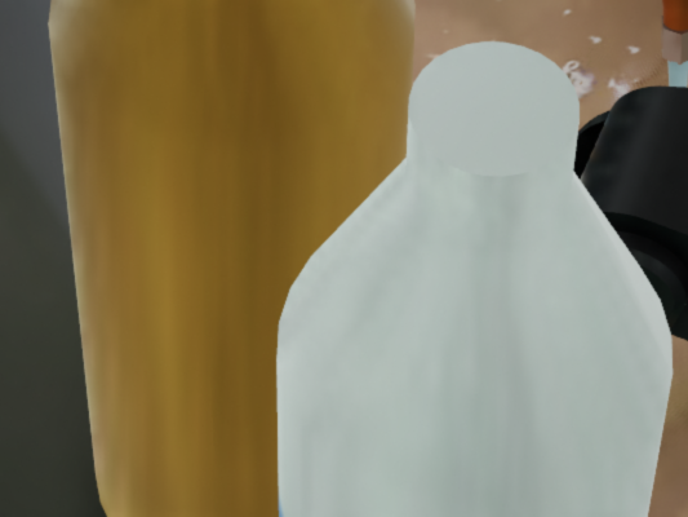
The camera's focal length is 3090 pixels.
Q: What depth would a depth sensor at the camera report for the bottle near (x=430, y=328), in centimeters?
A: 52.1 centimetres.
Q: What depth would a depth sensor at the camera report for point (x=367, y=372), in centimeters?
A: 53.3 centimetres.
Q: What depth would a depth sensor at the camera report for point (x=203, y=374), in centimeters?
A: 64.5 centimetres.
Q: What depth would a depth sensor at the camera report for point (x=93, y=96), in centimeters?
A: 58.9 centimetres.
